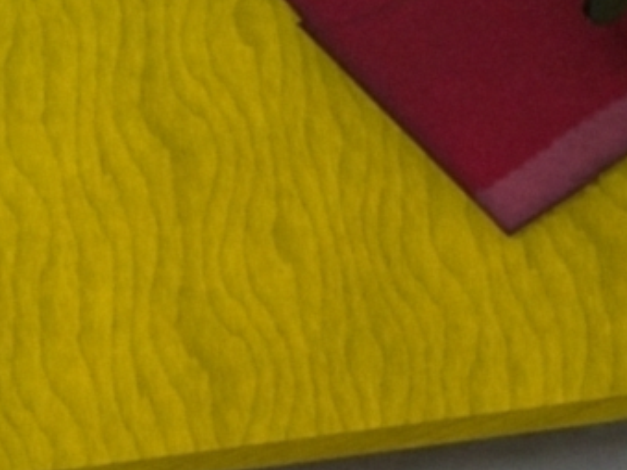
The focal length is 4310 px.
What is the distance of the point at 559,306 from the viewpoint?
1.134 meters

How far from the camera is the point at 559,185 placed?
1141 millimetres

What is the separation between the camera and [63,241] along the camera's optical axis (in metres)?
1.142

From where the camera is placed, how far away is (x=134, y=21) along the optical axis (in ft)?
3.821

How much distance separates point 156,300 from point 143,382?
0.023 metres

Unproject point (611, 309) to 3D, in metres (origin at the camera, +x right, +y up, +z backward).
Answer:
(0.078, -0.020, -1.133)

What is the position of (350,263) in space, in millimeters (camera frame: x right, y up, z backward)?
(10, -8, -1139)

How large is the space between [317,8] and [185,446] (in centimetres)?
12.7

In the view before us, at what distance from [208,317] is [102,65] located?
7.8cm

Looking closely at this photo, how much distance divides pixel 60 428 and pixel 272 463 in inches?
2.28

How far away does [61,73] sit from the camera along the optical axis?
115.9cm

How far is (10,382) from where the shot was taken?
3.700 feet

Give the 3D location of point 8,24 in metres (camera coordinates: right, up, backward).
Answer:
(-0.082, 0.057, -1.165)

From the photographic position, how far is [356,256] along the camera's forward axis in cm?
113.9

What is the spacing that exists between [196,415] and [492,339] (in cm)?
8.0

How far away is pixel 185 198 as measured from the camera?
1146 mm

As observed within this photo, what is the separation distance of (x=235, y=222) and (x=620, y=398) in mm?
112

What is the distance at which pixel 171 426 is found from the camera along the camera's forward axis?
3.684 feet
